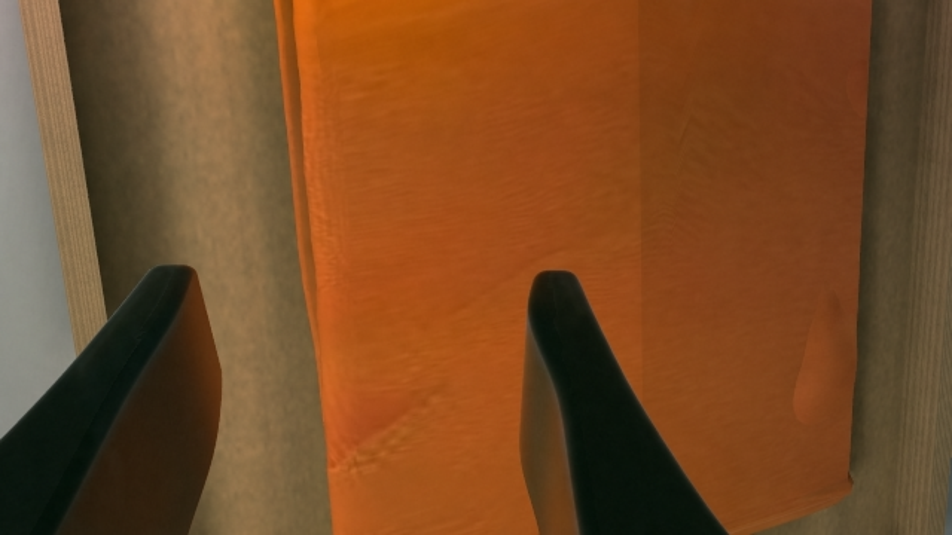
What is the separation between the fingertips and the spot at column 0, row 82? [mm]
165 millimetres

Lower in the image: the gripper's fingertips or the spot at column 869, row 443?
the spot at column 869, row 443

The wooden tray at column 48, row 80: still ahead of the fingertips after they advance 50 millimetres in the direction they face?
yes

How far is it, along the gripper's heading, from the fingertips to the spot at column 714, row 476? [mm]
107 millimetres

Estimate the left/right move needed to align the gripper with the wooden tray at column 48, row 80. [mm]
left: 81 millimetres

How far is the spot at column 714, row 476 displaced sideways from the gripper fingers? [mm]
right: 86 millimetres

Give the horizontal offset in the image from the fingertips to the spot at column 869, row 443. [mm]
right: 150 millimetres

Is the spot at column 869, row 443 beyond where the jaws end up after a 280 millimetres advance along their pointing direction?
no

